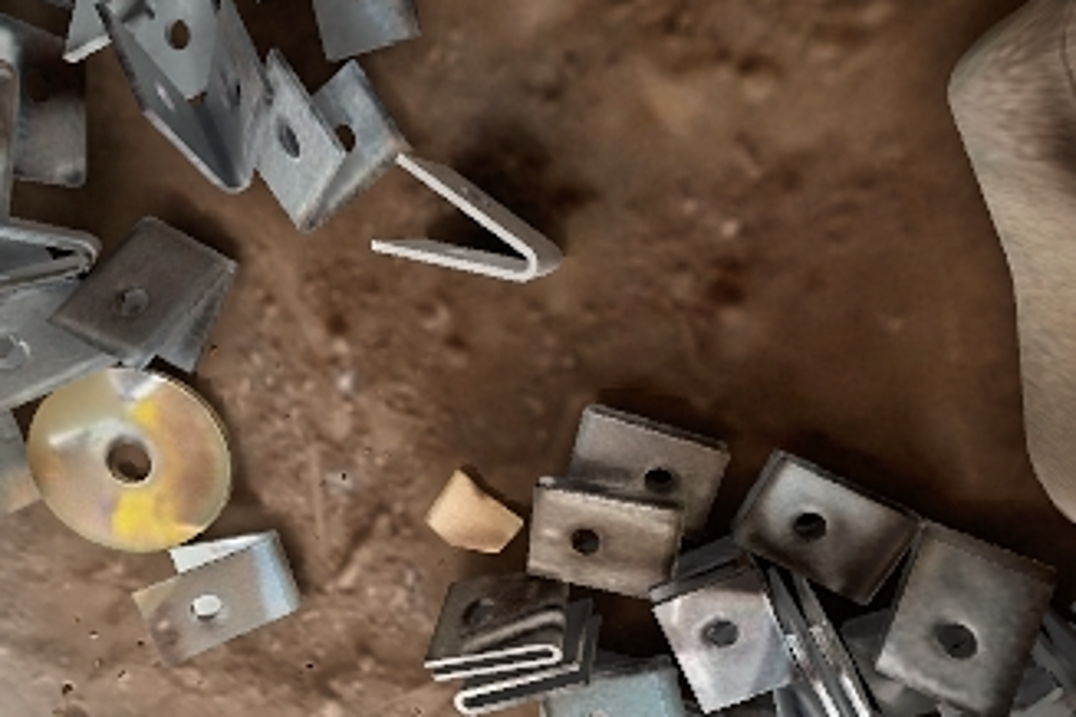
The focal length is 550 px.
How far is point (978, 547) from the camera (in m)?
0.142
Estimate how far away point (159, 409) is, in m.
0.184
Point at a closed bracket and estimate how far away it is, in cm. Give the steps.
Position in the image: (633, 527)
Endpoints: (533, 524), (677, 550)
Size in pixels = √((677 − 533)² + (550 − 524)²) = 146 px
Actual size ≈ 4.1 cm
Distance = focal length × actual size ÷ size in pixels = 550 × 4.1 ÷ 146 = 15.4 cm
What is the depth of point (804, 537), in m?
0.154
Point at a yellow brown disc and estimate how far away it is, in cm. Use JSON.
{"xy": [77, 481], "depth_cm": 19.0}
